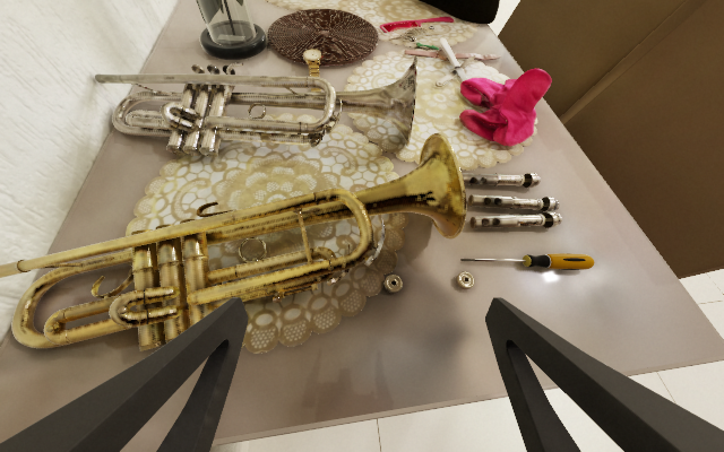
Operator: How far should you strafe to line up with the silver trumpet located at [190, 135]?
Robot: That's 24.7 cm left.
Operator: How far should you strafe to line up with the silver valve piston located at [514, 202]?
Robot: That's 21.2 cm right.
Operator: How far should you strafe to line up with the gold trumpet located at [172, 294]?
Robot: That's 18.0 cm left.
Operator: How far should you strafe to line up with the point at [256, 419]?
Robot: That's 10.0 cm left.
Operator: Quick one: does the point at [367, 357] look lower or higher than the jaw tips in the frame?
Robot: In the frame, the point at [367, 357] appears lower than the jaw tips.
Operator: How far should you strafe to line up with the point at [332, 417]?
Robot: That's 3.0 cm left.
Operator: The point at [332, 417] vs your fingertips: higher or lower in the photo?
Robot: In the photo, the point at [332, 417] appears lower than the fingertips.
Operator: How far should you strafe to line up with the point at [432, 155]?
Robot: That's 7.7 cm right.
